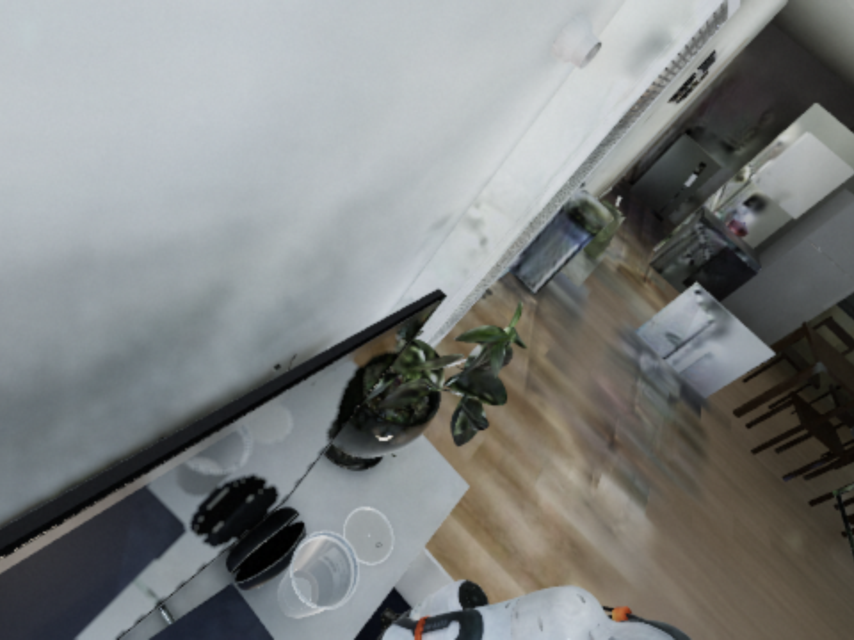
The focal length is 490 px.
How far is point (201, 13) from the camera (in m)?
0.361
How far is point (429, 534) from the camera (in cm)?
108.2
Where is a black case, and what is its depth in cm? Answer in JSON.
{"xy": [271, 550], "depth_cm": 87.9}
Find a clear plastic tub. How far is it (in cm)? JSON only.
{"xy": [321, 576], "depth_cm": 88.2}
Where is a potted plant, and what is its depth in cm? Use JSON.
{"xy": [376, 424], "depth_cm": 91.5}
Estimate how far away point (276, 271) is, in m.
0.780
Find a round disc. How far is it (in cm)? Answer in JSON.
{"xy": [372, 550], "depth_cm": 98.7}
